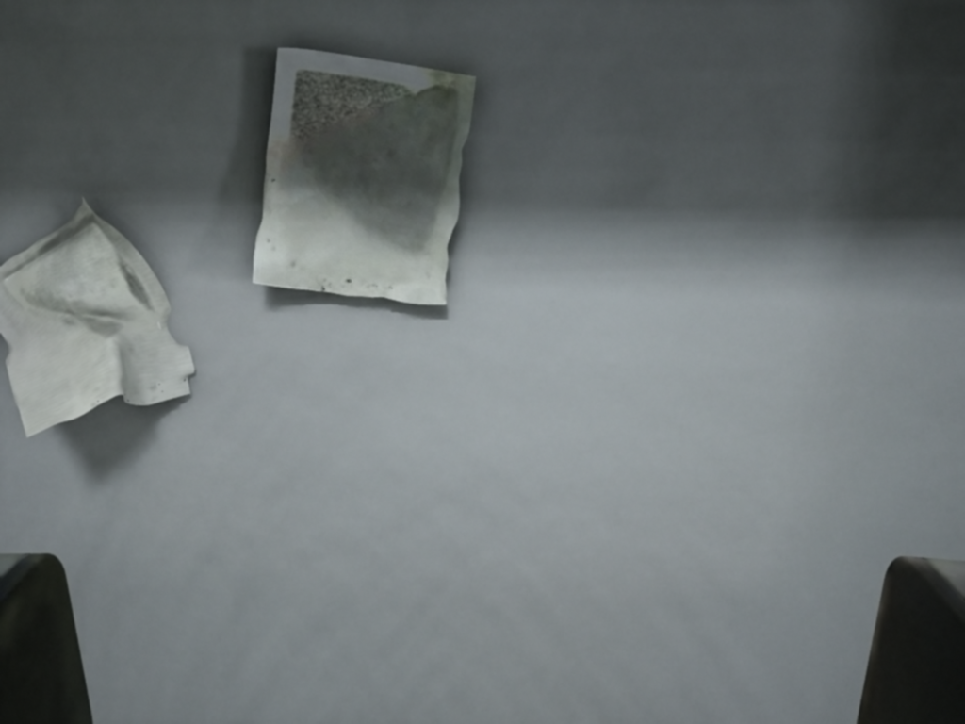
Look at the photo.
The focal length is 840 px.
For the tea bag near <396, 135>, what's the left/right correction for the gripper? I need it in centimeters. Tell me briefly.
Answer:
For the tea bag near <396, 135>: 2.7 cm to the left.
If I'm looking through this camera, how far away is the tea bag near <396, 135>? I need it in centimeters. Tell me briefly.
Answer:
Somewhere near 27.6 cm.
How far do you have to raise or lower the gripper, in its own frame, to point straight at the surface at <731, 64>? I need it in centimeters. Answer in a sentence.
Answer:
It's 5.5 cm up.
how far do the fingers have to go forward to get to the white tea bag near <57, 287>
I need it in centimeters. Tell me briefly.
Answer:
About 20.7 cm.
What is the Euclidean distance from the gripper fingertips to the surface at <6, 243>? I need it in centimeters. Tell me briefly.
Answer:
Something like 27.5 cm.
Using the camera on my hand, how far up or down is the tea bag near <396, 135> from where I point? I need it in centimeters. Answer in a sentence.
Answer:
It's 3.3 cm up.
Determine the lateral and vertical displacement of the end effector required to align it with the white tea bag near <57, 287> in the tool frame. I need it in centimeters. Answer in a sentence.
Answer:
To line the gripper up with the white tea bag near <57, 287> in its own frame, it should move 14.1 cm to the left and 1.6 cm down.
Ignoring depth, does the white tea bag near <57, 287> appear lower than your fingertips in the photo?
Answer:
No.
